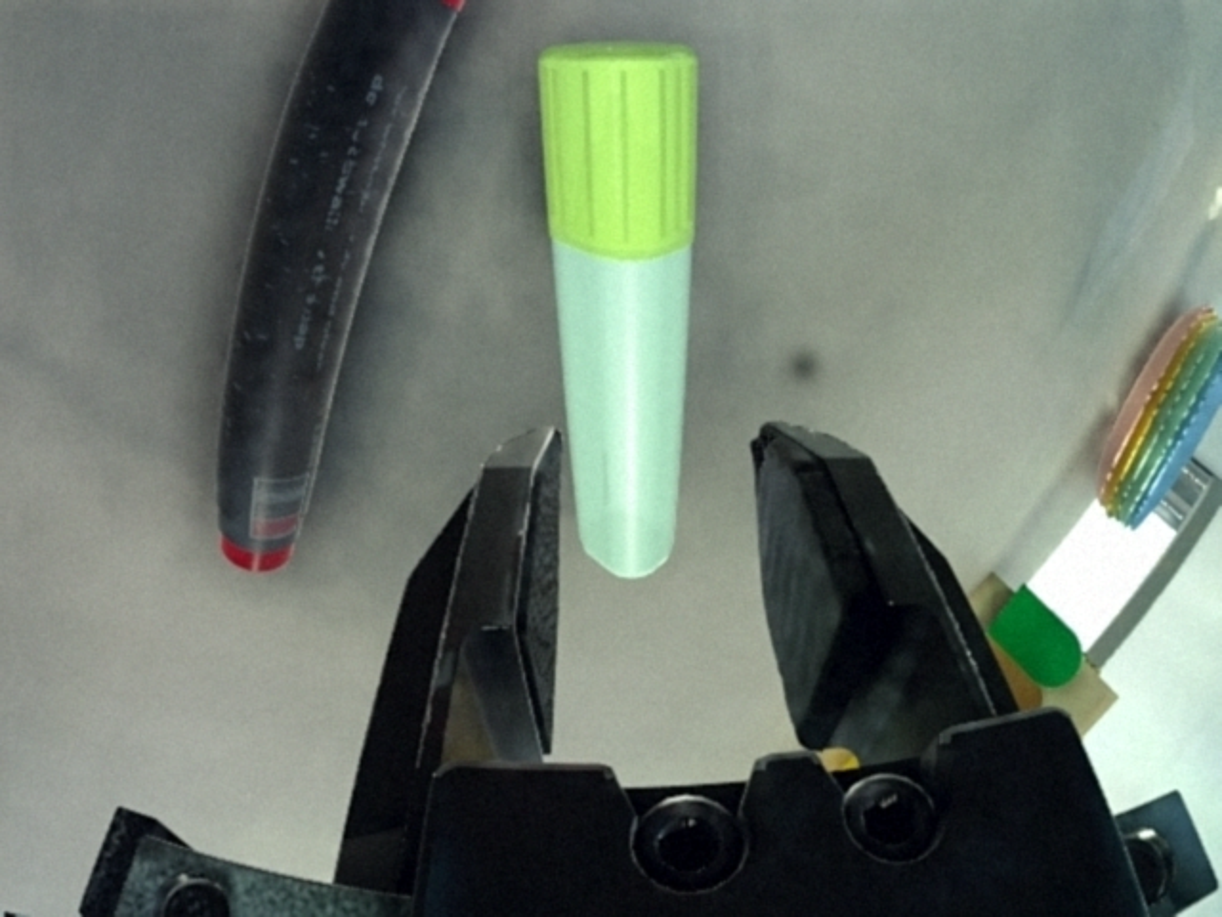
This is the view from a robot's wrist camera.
The camera sees the blue plate at pixel x=1171, y=467 at a depth of 40.8 cm.
The width of the green highlighter marker at pixel x=611, y=430 is 2.2 cm.
Relative to the camera, the plate at pixel x=1127, y=478 sits at a depth of 34.0 cm.
The yellow plate at pixel x=1123, y=461 sits 33.9 cm from the camera.
